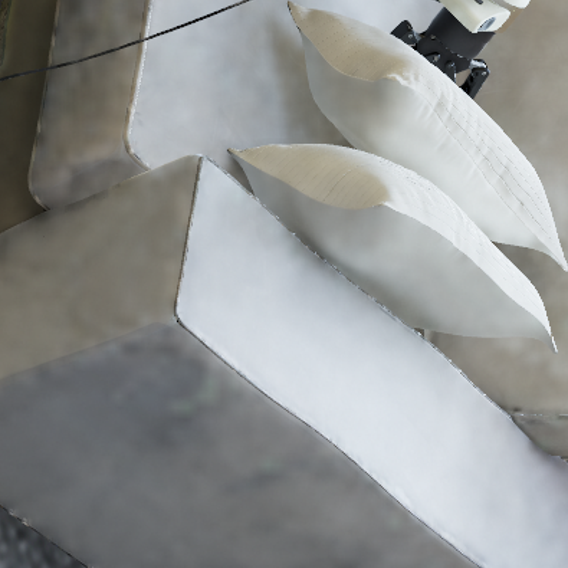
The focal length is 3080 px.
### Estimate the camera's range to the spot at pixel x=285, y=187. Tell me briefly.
Roughly 3.67 m from the viewpoint.

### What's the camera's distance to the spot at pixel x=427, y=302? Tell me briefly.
I'd estimate 3.75 m.

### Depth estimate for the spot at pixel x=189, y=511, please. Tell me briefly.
Somewhere near 3.73 m.

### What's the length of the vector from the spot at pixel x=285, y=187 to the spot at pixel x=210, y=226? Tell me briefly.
It comes to 0.16 m.

